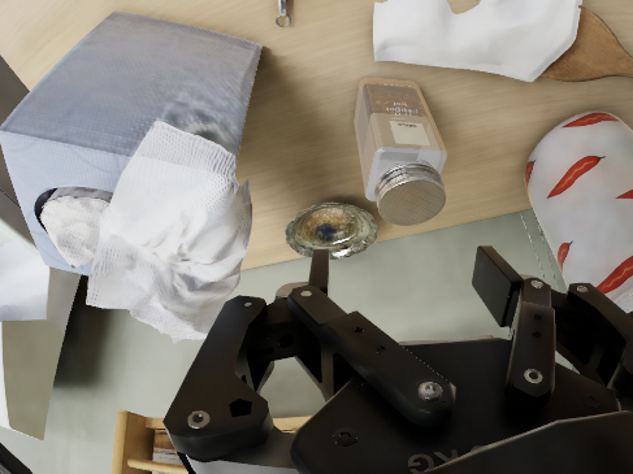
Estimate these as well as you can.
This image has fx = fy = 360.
Identify whichever of the blue grey tissue box near 170,112 and the wooden spoon near 603,61 lies farther from the camera. Answer in a sentence. Of the blue grey tissue box near 170,112 and the wooden spoon near 603,61, the more distant from the viewpoint is the wooden spoon.
Which is closer to the camera if you compare the white crumpled sheet near 553,8 and the dish near 347,231? Answer in a sentence. Weighing the white crumpled sheet near 553,8 against the dish near 347,231 for camera distance, the nearer is the white crumpled sheet.
How far does the camera sit from the point at 355,418? Answer in a sentence. Measured from the camera, the point at 355,418 is 0.070 meters away.
what's the gap in depth from the point at 346,60 to the point at 255,287
Answer in a sentence. The additional distance from the camera to the point at 255,287, beyond the point at 346,60, is 0.209 meters.
What is the depth value of the point at 311,53? Answer in a sentence. The picture puts the point at 311,53 at a depth of 0.224 meters.
